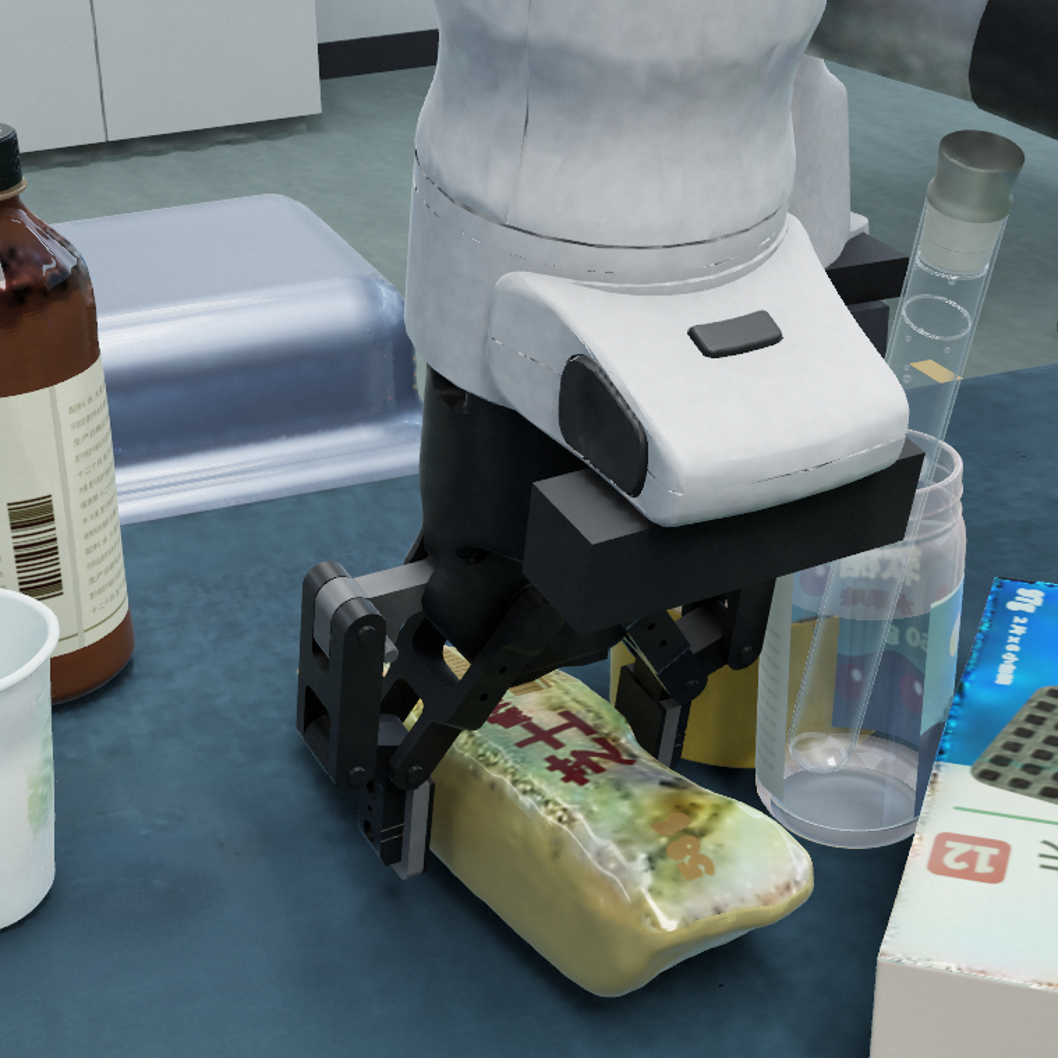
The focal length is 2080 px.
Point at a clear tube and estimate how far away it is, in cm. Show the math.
Location: (945, 299)
Endpoints: (890, 333), (968, 354)
Span in pixels = sqrt((968 - 890)^2 + (354 - 333)^2) = 81 px
Physical span ≈ 2.0 cm
Distance from the camera = focal length * physical span / span in pixels = 2080 * 2.0 / 81 = 51.4 cm
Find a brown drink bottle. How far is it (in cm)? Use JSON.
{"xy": [20, 347], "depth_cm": 64.7}
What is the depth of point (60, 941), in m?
0.595
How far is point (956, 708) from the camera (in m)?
0.589
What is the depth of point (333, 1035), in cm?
55.2
